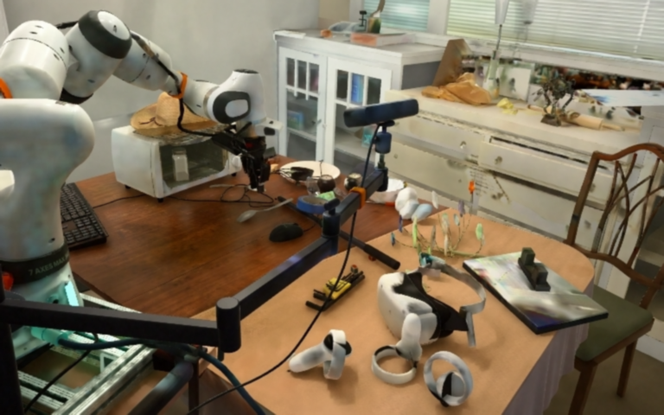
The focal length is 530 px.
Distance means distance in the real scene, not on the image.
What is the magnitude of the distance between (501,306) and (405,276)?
25.8 cm

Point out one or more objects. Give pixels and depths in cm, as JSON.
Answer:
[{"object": "colourful decoration", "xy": [414, 235], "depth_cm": 146.3}, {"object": "white vr controller", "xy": [332, 349], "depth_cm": 97.7}, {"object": "side chair", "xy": [621, 311], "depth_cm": 182.0}, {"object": "flat rectangular slab", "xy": [536, 303], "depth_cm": 121.6}, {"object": "vr headset", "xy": [394, 295], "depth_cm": 110.1}]

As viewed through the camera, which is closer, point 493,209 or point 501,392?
point 501,392

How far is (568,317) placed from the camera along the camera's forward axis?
46.12 inches

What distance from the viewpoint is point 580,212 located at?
204.7 centimetres

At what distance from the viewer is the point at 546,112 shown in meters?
2.44

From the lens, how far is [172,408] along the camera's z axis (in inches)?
76.34

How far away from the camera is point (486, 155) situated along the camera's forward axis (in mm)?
2552

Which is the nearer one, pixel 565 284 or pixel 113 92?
pixel 565 284

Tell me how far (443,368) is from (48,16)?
2.74 meters

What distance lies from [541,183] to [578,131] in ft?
0.92

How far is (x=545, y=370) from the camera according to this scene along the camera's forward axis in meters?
1.13

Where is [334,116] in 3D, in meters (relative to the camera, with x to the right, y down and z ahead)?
(0.014, -0.602, 3.492)

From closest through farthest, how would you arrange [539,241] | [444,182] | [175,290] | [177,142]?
[175,290] < [539,241] < [177,142] < [444,182]

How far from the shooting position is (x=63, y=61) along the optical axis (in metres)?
0.95

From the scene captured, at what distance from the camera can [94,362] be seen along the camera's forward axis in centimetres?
89.5

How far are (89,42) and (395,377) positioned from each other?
0.86 m

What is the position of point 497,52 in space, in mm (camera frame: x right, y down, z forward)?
(847, -794, 2709)
